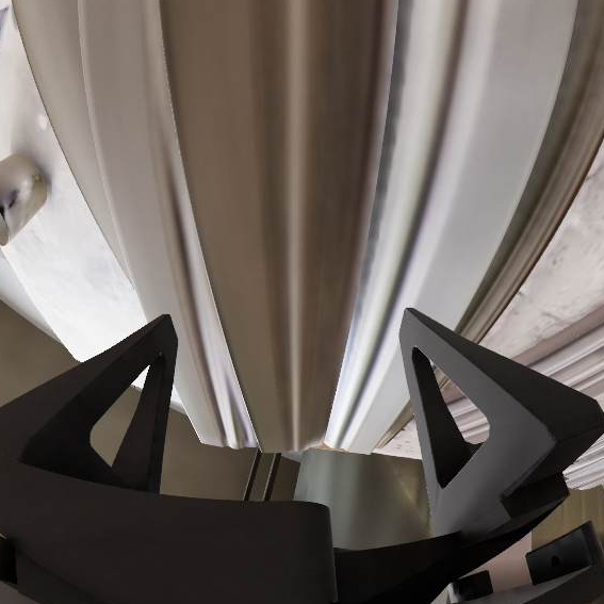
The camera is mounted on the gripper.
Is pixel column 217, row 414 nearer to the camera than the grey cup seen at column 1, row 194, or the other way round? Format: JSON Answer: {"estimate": "grey cup seen at column 1, row 194"}
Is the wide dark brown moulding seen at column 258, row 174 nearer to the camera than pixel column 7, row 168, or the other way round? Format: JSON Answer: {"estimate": "wide dark brown moulding seen at column 258, row 174"}
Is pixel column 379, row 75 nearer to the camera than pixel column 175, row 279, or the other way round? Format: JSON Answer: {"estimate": "pixel column 379, row 75"}
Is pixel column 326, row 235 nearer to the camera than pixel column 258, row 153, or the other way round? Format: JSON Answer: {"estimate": "pixel column 258, row 153"}
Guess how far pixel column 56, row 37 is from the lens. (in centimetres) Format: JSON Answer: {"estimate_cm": 8.3}
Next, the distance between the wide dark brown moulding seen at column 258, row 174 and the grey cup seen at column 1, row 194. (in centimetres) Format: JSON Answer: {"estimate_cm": 21.3}
